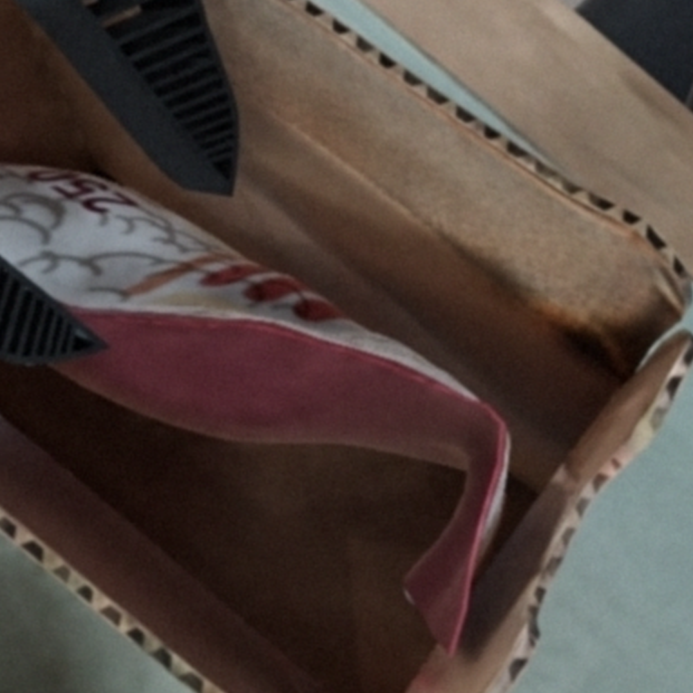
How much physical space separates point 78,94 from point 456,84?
0.148 meters

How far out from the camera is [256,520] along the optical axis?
43.9 centimetres

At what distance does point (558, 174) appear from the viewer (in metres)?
0.264

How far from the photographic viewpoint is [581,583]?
17.15 inches

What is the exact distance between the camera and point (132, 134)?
30.3 cm

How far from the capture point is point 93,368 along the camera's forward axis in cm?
33.8

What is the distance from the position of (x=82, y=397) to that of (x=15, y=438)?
5.97 inches

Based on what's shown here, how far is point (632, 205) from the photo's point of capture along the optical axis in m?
0.482

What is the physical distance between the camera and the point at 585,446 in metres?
0.296

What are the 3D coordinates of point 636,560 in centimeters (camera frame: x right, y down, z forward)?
(9.4, 6.9, 43.8)

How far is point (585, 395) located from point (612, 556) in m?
0.122

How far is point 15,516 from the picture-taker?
0.250 metres

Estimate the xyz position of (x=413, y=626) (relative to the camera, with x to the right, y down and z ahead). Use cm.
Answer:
(2.1, 8.9, 42.7)

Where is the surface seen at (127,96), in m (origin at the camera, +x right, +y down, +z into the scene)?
(-0.046, -0.053, 0.285)

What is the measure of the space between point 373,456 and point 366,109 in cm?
17.0

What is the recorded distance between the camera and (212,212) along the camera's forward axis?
1.424 ft

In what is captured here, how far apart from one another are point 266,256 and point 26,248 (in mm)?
99
